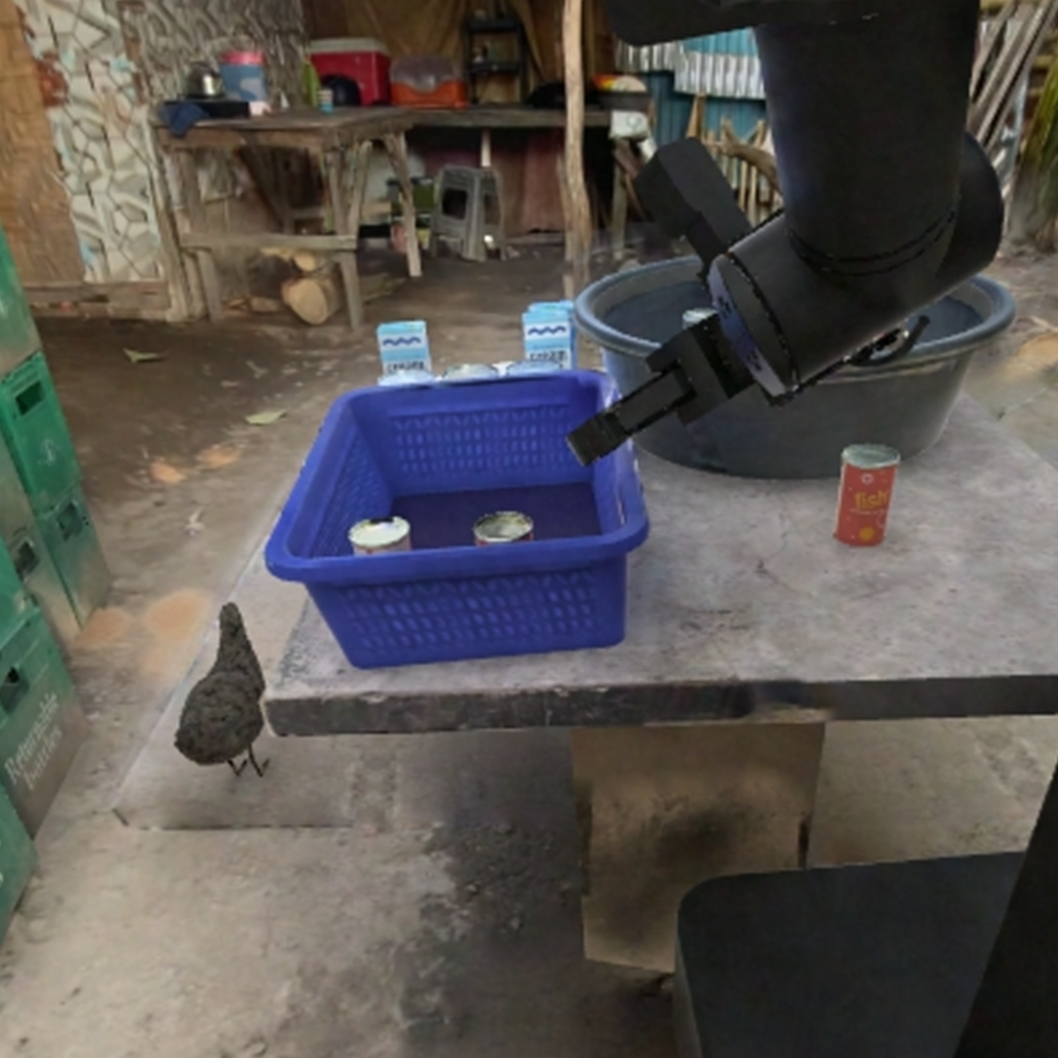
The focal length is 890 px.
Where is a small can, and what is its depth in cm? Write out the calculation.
Pixel: (858, 467)
Endpoints: (856, 548), (873, 444)
Span in pixels = sqrt((873 - 856)^2 + (548 - 444)^2) = 105 px
Real span: about 10.0 cm
Depth = focal length * real span / span in pixels = 890 * 10.0 / 105 = 84.8 cm
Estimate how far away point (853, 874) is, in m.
1.097
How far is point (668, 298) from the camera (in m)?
1.258
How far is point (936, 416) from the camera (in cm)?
99.8
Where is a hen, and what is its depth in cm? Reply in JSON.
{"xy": [226, 697], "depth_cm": 153.8}
